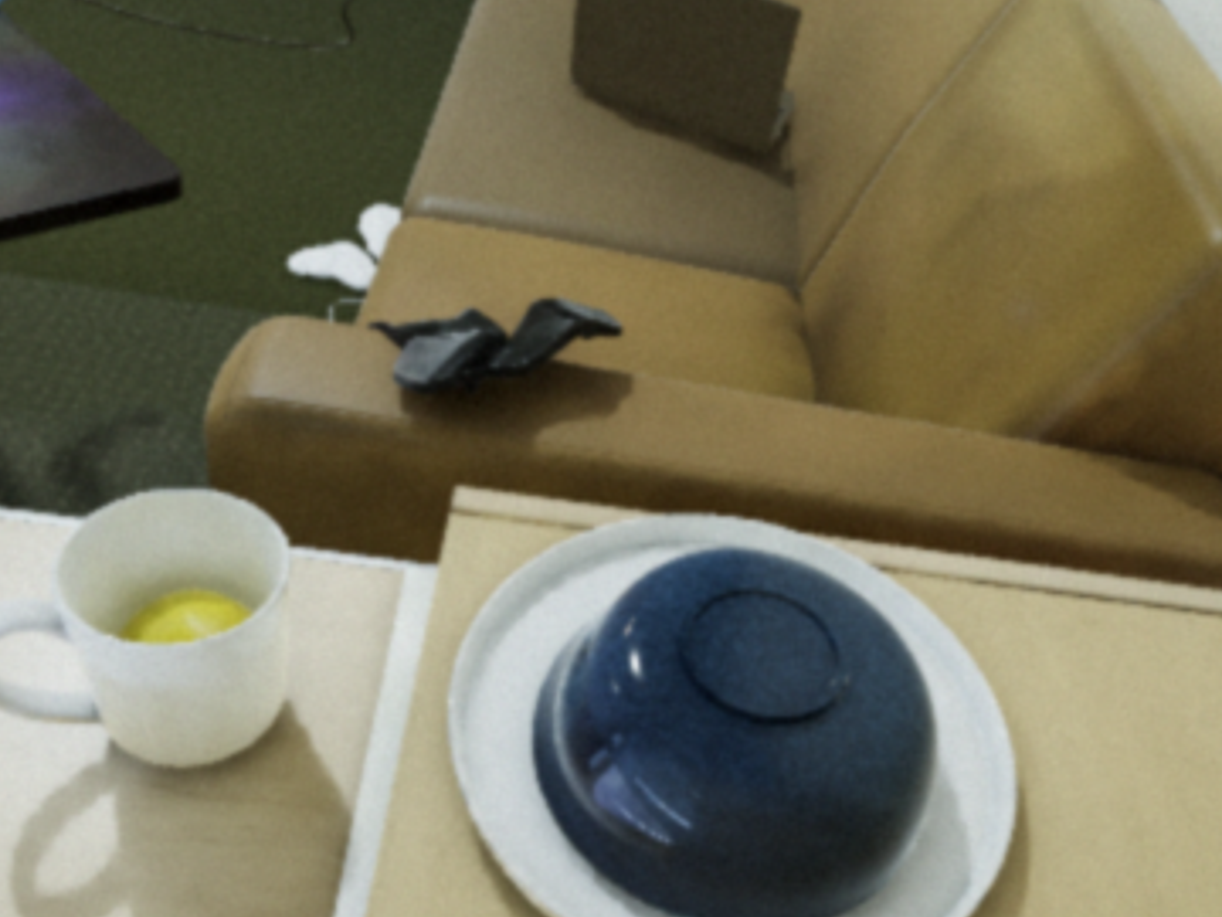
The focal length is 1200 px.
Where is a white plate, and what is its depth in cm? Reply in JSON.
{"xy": [534, 854], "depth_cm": 49.3}
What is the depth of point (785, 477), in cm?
76.5
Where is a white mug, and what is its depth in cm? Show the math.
Position in the image: (103, 555)
Edge pixels: (101, 723), (179, 489)
Apparent size = sqrt((179 - 101)**2 + (723 - 489)**2) = 247 px
Real size ~ 10.5 cm
Distance from the camera = focal length * real size / apparent size = 1200 * 10.5 / 247 = 51.0 cm
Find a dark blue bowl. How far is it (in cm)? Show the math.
Position in the image: (683, 711)
Edge pixels: (607, 611), (882, 885)
Apparent size = sqrt((882 - 607)**2 + (885 - 611)**2) = 388 px
Real size ~ 16.2 cm
Distance from the camera = focal length * real size / apparent size = 1200 * 16.2 / 388 = 50.1 cm
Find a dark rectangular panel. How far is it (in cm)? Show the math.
Position in the image: (721, 45)
Edge pixels: (573, 7), (783, 80)
Apparent size = sqrt((783 - 573)**2 + (80 - 7)**2) = 222 px
Real size ~ 28.5 cm
Distance from the camera = focal length * real size / apparent size = 1200 * 28.5 / 222 = 154.1 cm
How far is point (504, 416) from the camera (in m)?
0.75
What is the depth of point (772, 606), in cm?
52.8
